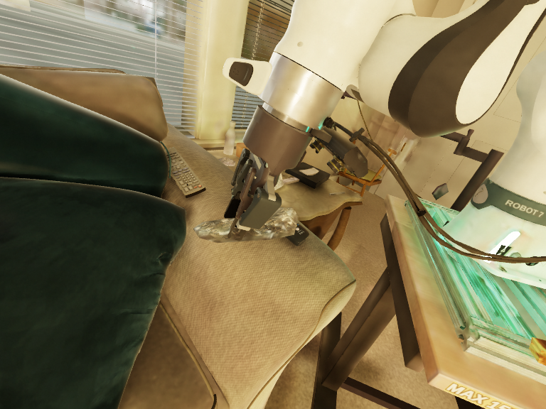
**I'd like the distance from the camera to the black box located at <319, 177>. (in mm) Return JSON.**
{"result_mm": 1074}

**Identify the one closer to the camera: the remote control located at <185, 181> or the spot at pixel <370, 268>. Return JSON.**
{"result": "remote control located at <185, 181>"}

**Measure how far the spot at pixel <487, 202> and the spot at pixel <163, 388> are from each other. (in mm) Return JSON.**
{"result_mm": 677}

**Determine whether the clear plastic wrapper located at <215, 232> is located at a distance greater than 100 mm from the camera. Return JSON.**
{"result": true}

